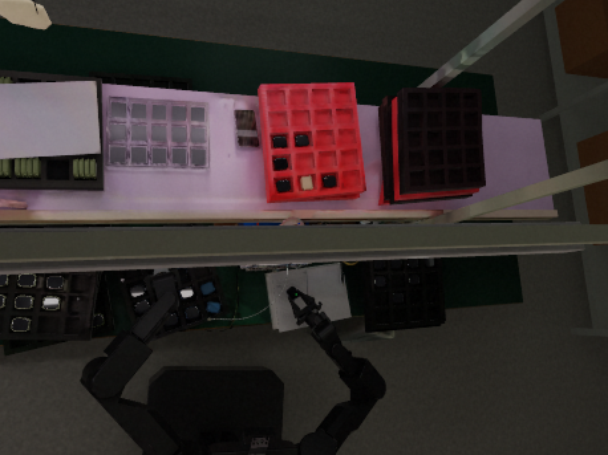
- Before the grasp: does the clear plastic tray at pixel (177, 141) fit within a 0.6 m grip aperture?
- Yes
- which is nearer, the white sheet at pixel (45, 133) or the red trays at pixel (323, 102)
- The white sheet
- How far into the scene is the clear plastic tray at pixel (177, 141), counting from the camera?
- 1.51 m
